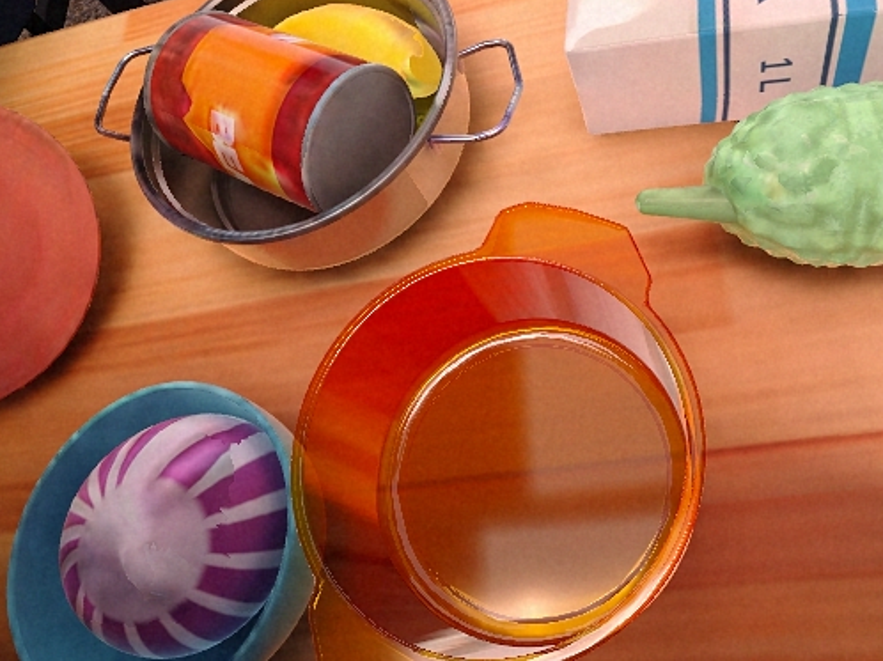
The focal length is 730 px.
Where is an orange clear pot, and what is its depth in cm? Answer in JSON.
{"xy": [435, 518], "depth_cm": 17.6}
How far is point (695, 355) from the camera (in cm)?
17.8
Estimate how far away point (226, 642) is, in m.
0.175
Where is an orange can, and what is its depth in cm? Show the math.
Pixel: (339, 101)
Edge pixels: (252, 184), (301, 37)
Size in the image = sqrt((301 - 252)**2 + (184 - 37)**2) = 155 px
Physical size ~ 4.1 cm
Depth = focal length * physical size / size in the image = 730 * 4.1 / 155 = 19.3 cm
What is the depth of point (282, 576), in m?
0.151
